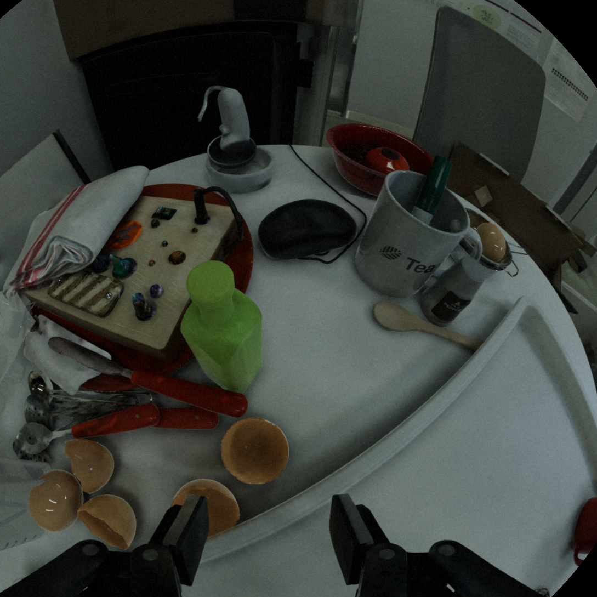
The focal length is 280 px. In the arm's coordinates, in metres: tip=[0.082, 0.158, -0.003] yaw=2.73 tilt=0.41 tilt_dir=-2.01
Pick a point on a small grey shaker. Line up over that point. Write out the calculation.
Small grey shaker: pixel (465, 272)
Spot straight below the gripper: (266, 485)
Gap right in the image ≈ 0.165 m
Gap up in the image ≈ 0.149 m
Image right, in the arm's axes = (cos(yaw), sin(yaw)) = (cos(2.73), sin(2.73)) = (-0.916, 0.400)
Image up, in the arm's axes = (-sin(yaw), cos(yaw)) = (-0.400, -0.916)
Move = gap right * image right + gap up * image up = 0.165 * (-0.916, 0.400) + 0.149 * (-0.400, -0.916) = (-0.211, -0.070) m
Goal = tip + move = (0.082, 0.158) + (-0.211, -0.070) = (-0.129, 0.088) m
Distance to move = sqrt((-0.211)^2 + (-0.070)^2) = 0.222 m
Lined up before moving (within 0.02 m)? 0.222 >= 0.02, so no
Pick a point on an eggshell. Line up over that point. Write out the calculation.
Eggshell: pixel (251, 450)
Spot straight below the gripper: (266, 485)
Gap right in the image ≈ -0.011 m
Gap up in the image ≈ 0.028 m
Image right, in the arm's axes = (cos(yaw), sin(yaw)) = (cos(2.73), sin(2.73)) = (-0.916, 0.400)
Image up, in the arm's axes = (-sin(yaw), cos(yaw)) = (-0.400, -0.916)
Move = gap right * image right + gap up * image up = -0.011 * (-0.916, 0.400) + 0.028 * (-0.400, -0.916) = (-0.001, -0.030) m
Goal = tip + move = (0.082, 0.158) + (-0.001, -0.030) = (0.081, 0.128) m
Distance to move = sqrt((-0.001)^2 + (-0.030)^2) = 0.030 m
Lined up before moving (within 0.02 m)? 0.030 >= 0.02, so no
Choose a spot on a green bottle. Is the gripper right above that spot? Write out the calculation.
Green bottle: pixel (225, 357)
Spot straight below the gripper: (266, 485)
Gap right in the image ≈ -0.022 m
Gap up in the image ≈ 0.073 m
Image right, in the arm's axes = (cos(yaw), sin(yaw)) = (cos(2.73), sin(2.73)) = (-0.916, 0.400)
Image up, in the arm's axes = (-sin(yaw), cos(yaw)) = (-0.400, -0.916)
Move = gap right * image right + gap up * image up = -0.022 * (-0.916, 0.400) + 0.073 * (-0.400, -0.916) = (-0.009, -0.076) m
Goal = tip + move = (0.082, 0.158) + (-0.009, -0.076) = (0.073, 0.082) m
Distance to move = sqrt((-0.009)^2 + (-0.076)^2) = 0.077 m
Lined up (within 0.02 m)? 0.077 >= 0.02, so no
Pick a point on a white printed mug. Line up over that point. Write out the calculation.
White printed mug: pixel (386, 245)
Spot straight below the gripper: (266, 485)
Gap right in the image ≈ 0.099 m
Gap up in the image ≈ 0.178 m
Image right, in the arm's axes = (cos(yaw), sin(yaw)) = (cos(2.73), sin(2.73)) = (-0.916, 0.400)
Image up, in the arm's axes = (-sin(yaw), cos(yaw)) = (-0.400, -0.916)
Move = gap right * image right + gap up * image up = 0.099 * (-0.916, 0.400) + 0.178 * (-0.400, -0.916) = (-0.162, -0.123) m
Goal = tip + move = (0.082, 0.158) + (-0.162, -0.123) = (-0.080, 0.035) m
Distance to move = sqrt((-0.162)^2 + (-0.123)^2) = 0.203 m
Lined up before moving (within 0.02 m)? 0.203 >= 0.02, so no
